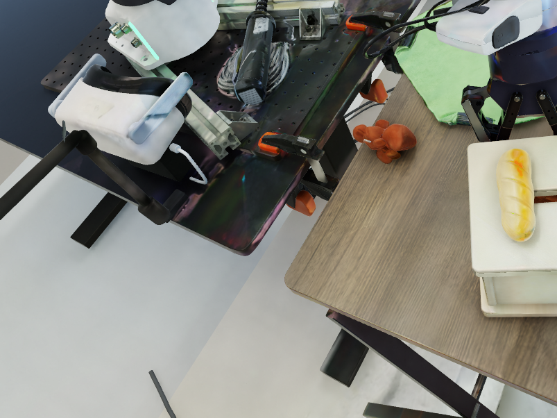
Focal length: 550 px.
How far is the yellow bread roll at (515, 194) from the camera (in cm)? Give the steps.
Real size ≈ 3.2 cm
Endpoints: (499, 196), (533, 193)
Size in the image = √((533 − 499)² + (196 − 193)²) = 34 px
Distance = focal length × real size ÷ size in the image = 550 × 3.2 ÷ 34 = 51.8 cm
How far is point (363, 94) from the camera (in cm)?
106.4
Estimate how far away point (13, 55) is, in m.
1.193
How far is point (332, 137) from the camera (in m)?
0.966
